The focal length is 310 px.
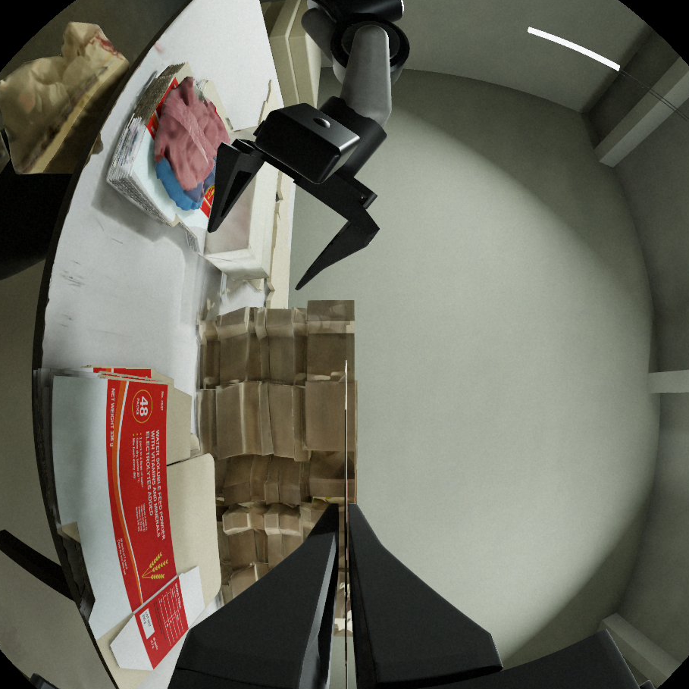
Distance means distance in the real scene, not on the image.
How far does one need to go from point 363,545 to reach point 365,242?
0.633ft

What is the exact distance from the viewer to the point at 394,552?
4.704ft

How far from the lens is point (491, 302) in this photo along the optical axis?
1613mm

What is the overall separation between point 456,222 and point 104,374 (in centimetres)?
186.9

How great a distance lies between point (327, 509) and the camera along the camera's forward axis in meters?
0.092

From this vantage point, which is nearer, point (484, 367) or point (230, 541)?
point (230, 541)

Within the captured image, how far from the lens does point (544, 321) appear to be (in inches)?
62.72

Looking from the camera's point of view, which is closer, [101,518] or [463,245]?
[101,518]

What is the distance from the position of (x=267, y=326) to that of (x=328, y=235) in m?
1.352

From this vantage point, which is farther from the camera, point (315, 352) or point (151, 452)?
point (315, 352)

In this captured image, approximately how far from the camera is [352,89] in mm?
166

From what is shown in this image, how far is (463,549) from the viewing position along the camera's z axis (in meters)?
1.422

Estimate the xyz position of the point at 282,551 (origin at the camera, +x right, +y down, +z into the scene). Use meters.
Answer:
(-0.103, 0.337, 0.424)

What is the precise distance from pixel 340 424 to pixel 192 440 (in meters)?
0.216

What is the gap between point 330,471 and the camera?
1.494 feet

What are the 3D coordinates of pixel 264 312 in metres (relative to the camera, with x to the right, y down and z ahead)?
(-0.123, -0.050, 0.472)

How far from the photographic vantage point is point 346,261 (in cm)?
165.9

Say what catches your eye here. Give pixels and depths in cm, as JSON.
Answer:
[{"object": "carton", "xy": [161, 202], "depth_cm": 28.4}, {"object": "red printed cardboard sheet", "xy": [100, 436], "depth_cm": 18.9}, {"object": "pink cloth", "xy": [180, 159], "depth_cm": 27.1}]
